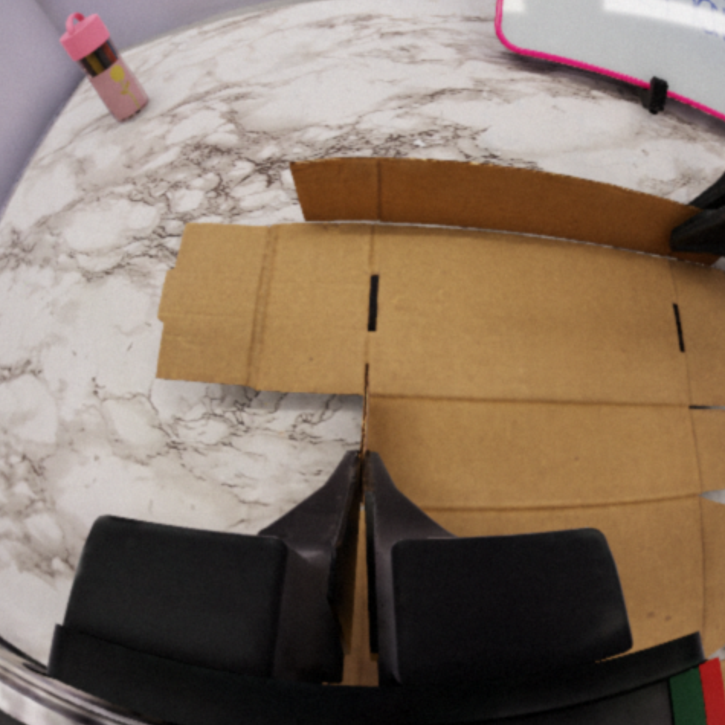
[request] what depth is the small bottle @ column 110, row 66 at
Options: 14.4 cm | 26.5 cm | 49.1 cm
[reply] 26.5 cm
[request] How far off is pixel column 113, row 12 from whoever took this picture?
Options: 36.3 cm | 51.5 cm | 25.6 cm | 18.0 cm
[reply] 36.3 cm
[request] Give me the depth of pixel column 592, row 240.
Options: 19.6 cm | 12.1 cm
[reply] 19.6 cm
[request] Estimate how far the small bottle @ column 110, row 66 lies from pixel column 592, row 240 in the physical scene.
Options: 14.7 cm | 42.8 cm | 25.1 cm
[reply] 42.8 cm
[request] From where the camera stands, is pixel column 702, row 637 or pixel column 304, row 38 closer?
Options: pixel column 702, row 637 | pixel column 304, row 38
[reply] pixel column 702, row 637
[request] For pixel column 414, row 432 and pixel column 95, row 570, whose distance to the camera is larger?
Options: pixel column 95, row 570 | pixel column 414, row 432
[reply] pixel column 414, row 432
